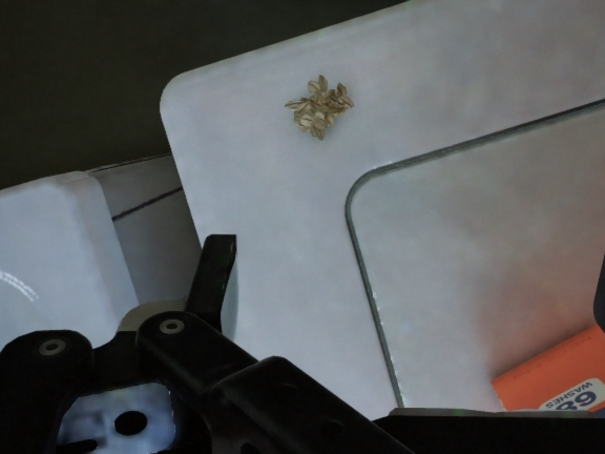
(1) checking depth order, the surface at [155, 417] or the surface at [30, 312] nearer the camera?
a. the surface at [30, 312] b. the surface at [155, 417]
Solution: b
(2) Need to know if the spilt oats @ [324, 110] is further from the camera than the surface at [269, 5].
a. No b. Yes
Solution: a
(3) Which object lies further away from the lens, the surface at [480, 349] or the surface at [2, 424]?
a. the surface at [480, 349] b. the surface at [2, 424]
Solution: a
